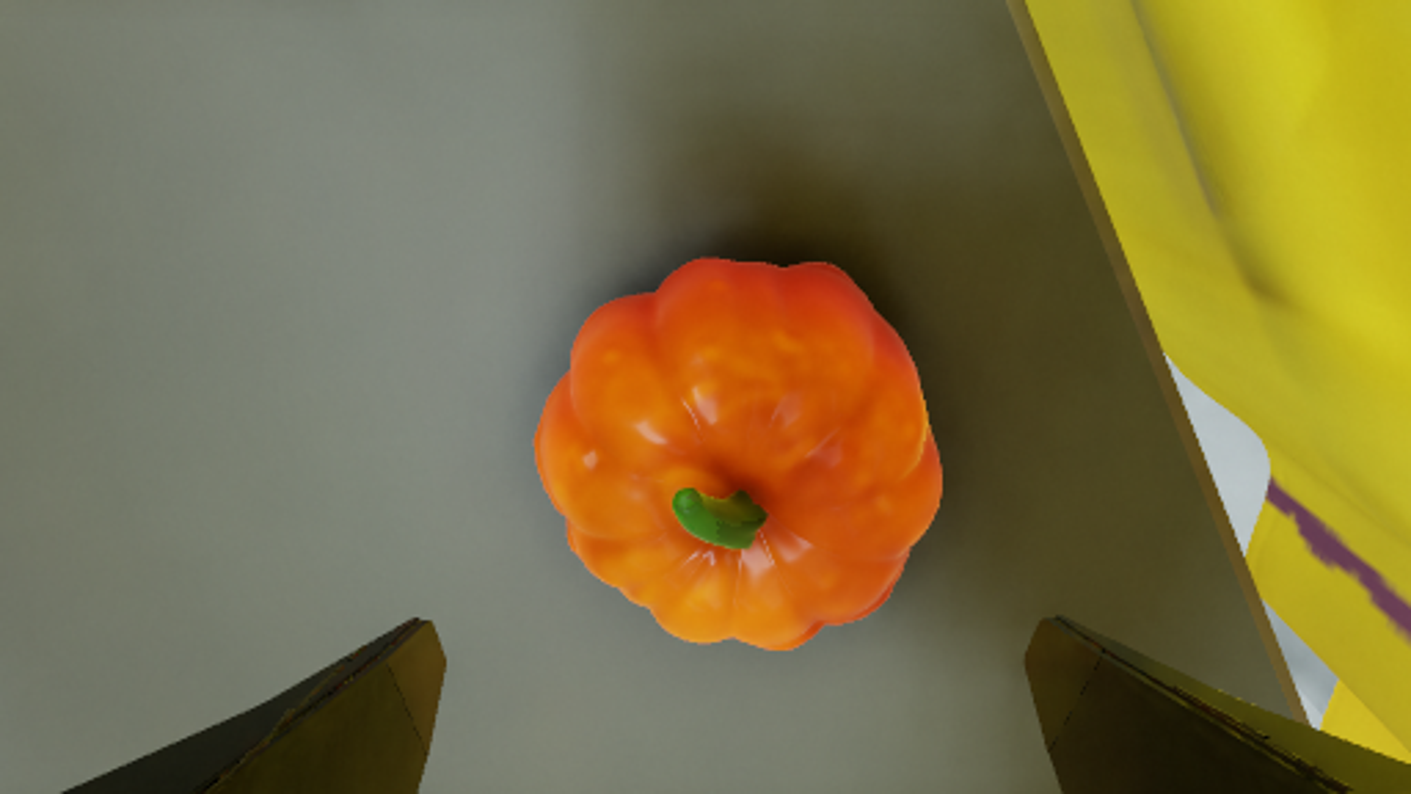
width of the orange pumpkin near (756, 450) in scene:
7cm
